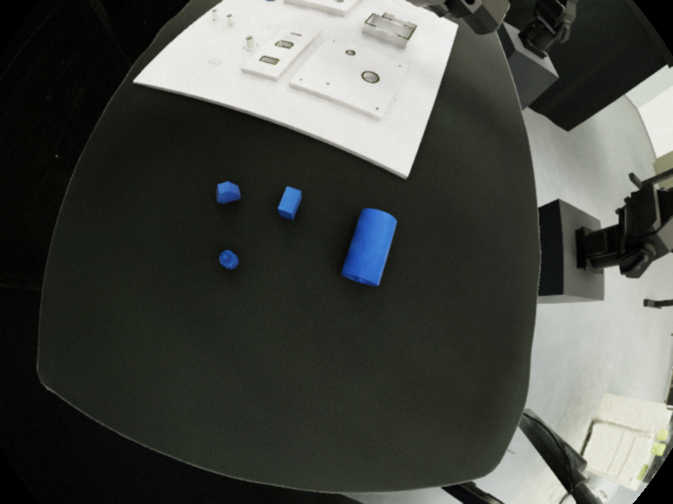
Prompt: Estimate the real-world distance between the blue rectangular block at pixel (289, 208) and the white task board at pixel (387, 87). I need it in cm.
Response: 18.7

Prompt: How wide does the large blue cylinder measure in cm?
Response: 3.1

Prompt: How far would I have to move to get from the small blue block at pixel (227, 192) to the large blue cylinder at pixel (366, 257) in a straight line in cm?
Response: 12.8

Prompt: The small blue block at pixel (227, 192) — depth in cm?
Response: 21.2

